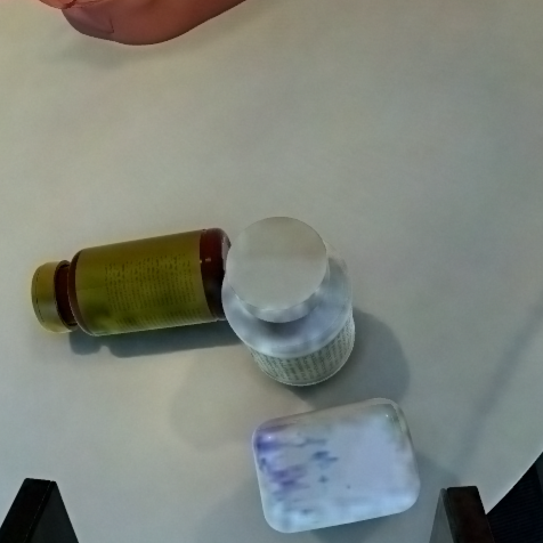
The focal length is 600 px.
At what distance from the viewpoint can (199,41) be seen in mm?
416

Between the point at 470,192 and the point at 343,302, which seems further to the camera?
the point at 470,192

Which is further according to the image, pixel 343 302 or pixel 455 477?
pixel 455 477

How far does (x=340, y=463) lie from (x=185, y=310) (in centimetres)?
12.6

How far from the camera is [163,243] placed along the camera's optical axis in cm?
29.9

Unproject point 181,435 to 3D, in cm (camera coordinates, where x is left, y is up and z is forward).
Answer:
(4.8, -8.6, 30.6)

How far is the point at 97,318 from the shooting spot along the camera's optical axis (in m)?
0.30

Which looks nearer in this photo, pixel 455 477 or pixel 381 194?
pixel 455 477

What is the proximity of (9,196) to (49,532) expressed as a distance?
13.08 inches

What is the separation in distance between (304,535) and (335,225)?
171 millimetres

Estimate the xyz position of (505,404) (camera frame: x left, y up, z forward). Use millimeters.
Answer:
(-120, -69, 286)

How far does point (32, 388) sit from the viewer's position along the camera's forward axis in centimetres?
32.9

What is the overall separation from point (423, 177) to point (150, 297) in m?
0.17

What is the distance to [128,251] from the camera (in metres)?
0.30

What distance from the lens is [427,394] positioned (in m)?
0.29

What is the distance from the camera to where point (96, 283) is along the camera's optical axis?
0.29 metres

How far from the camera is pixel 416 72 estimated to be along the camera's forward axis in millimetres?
377
